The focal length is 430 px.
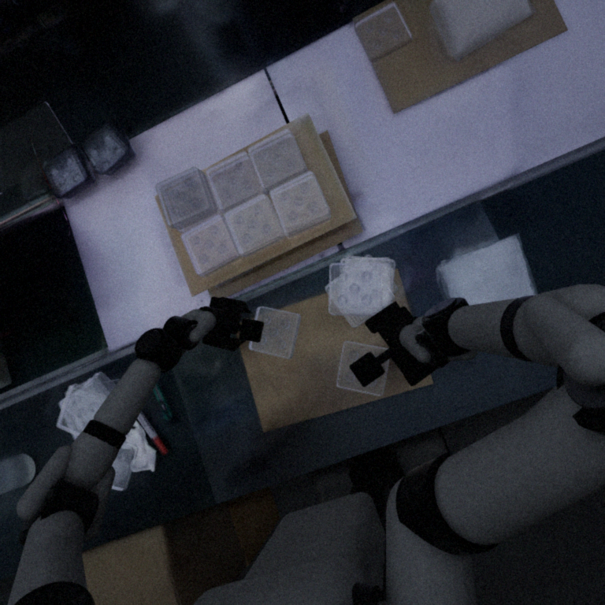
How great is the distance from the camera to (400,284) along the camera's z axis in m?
0.931

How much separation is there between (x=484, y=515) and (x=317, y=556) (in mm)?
267

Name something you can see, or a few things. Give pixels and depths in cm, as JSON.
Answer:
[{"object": "dark grey block", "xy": [68, 172], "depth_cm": 108.9}, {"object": "brown cardboard sheet", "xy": [421, 72], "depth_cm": 95.7}, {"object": "plastic tray", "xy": [361, 296], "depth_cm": 82.6}]

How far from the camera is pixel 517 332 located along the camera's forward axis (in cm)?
38.6

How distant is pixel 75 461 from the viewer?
0.641 meters

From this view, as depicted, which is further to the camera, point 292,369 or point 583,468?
point 292,369

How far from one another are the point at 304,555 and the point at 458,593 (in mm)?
229

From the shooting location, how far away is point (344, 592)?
39.3 cm

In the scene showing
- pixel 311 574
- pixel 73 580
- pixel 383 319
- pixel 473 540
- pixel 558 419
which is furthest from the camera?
pixel 383 319

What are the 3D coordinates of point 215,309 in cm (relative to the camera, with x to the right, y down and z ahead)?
(-17.5, 1.5, 86.8)

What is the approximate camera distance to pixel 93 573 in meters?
1.039

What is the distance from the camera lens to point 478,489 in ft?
1.151

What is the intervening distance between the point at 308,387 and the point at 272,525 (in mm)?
908

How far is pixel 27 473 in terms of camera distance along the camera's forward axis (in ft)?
3.478

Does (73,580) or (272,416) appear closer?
(73,580)

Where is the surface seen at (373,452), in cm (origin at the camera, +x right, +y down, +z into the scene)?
(23.6, 50.2, 144.2)

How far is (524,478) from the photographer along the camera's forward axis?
0.320 meters

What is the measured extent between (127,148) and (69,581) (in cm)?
91.8
